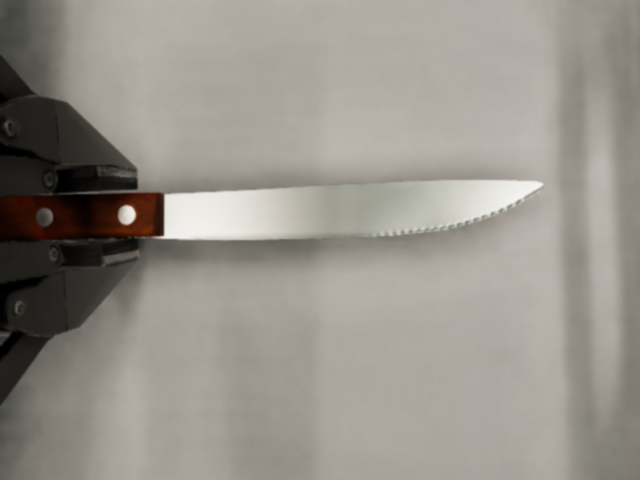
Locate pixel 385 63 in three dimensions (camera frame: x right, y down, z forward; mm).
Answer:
(21, -57, 172)

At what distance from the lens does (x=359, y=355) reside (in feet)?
0.549

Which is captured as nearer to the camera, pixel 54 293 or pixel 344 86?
pixel 54 293

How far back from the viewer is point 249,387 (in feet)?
0.562

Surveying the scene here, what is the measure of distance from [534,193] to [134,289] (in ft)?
0.423

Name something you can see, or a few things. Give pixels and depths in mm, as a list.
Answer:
- knife (342, 204): 150 mm

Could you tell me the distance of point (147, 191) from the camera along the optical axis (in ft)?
0.589

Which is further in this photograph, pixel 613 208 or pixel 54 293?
pixel 613 208

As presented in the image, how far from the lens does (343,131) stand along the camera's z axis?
0.172 m

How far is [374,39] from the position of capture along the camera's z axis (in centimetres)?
17.2

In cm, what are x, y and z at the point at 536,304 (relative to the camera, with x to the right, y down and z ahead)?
(6.6, 2.0, 16.1)

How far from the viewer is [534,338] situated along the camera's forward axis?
161mm

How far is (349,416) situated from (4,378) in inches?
3.94

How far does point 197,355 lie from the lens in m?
0.174

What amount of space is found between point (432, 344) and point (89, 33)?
15.8 centimetres

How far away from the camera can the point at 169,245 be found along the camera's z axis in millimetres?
177

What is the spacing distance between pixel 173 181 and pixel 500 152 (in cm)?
10.7
